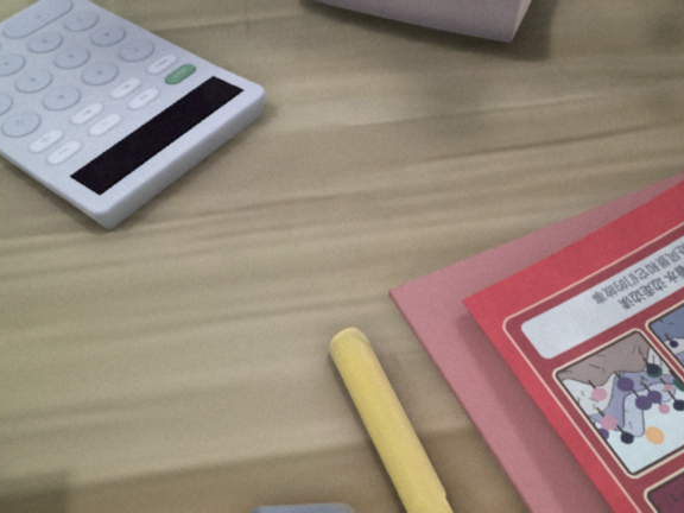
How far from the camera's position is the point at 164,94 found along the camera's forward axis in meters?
0.33

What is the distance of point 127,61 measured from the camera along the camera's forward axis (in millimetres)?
349

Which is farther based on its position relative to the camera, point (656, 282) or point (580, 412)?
point (656, 282)

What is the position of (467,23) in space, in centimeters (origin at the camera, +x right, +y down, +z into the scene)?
(5.5, -10.3, 35.3)

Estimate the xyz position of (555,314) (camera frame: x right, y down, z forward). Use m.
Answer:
(0.067, 0.018, 0.252)

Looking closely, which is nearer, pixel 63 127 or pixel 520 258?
pixel 520 258

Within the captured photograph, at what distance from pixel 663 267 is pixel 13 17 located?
0.31 metres

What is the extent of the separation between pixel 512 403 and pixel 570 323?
0.103 ft

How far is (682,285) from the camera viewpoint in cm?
26.3

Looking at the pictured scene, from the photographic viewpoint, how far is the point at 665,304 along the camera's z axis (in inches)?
10.12

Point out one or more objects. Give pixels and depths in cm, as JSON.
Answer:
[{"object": "white calculator", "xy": [162, 114], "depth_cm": 32.3}, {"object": "yellow pen", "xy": [418, 481], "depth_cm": 22.1}]

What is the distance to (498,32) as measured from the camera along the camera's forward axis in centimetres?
35.4

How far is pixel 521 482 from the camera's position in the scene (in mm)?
227

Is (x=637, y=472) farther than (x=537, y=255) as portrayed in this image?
No

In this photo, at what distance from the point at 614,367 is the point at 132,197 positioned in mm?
177

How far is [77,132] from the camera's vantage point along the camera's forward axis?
1.052 ft

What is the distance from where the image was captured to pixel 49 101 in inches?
13.12

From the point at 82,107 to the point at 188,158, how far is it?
56 mm
